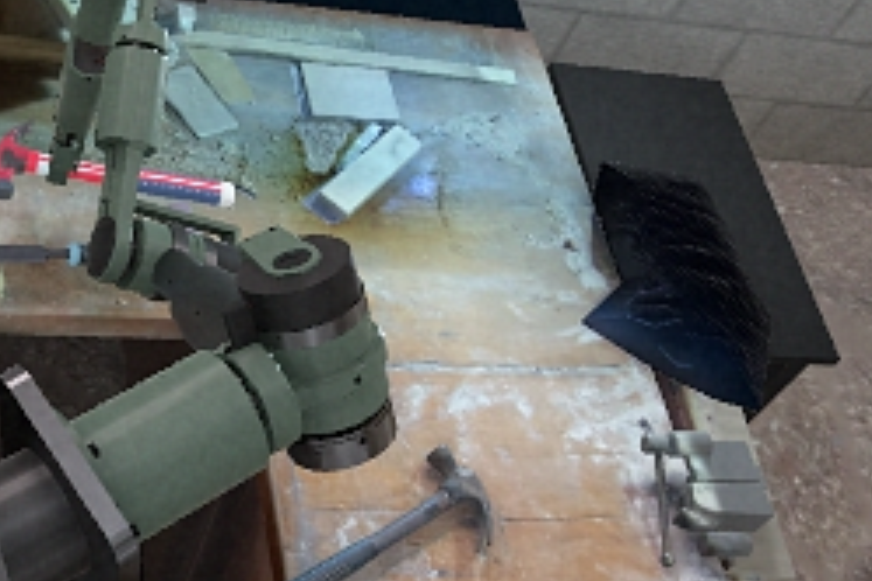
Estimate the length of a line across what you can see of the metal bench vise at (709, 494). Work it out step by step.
Actual size ≈ 15.0 cm
Edges: (699, 430), (719, 555)
Apparent size = √((719 − 699)² + (555 − 430)²) = 127 px
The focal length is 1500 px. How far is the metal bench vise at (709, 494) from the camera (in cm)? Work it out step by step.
Distance = focal length × actual size ÷ apparent size = 1500 × 15.0 ÷ 127 = 177.2 cm
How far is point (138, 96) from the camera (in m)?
1.42
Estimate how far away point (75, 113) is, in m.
1.60
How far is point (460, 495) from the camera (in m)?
1.72
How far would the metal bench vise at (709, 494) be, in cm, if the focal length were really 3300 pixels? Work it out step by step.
Distance = focal length × actual size ÷ apparent size = 3300 × 15.0 ÷ 127 = 389.8 cm
